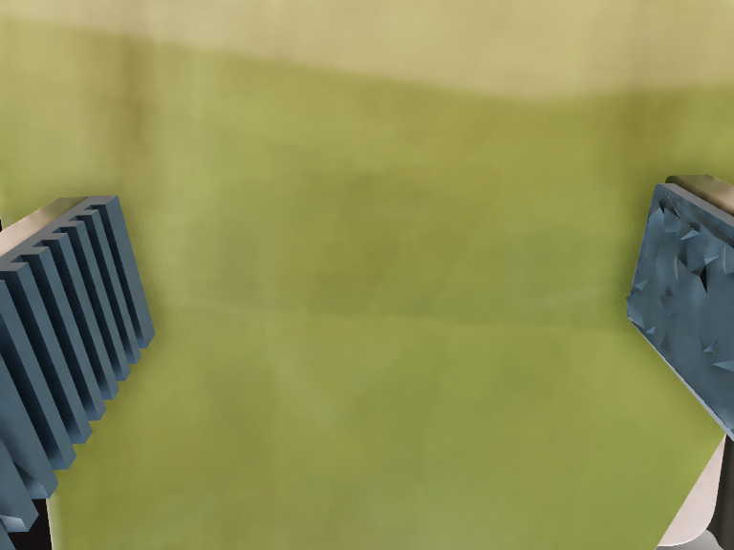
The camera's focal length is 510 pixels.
Judge whether the spot at x=586, y=385 lies more than 9 inches away from the camera.
=> Nope
Where along the depth axis is the spot at x=500, y=484, counting from the camera, in inches? Reply in plain English.
=> In this image, the depth of the spot at x=500, y=484 is roughly 4.0 inches.
Guess how far the spot at x=406, y=273 is from the lens. Answer in inches. Reply in plain English.
=> The distance between the lens and the spot at x=406, y=273 is 3.7 inches.
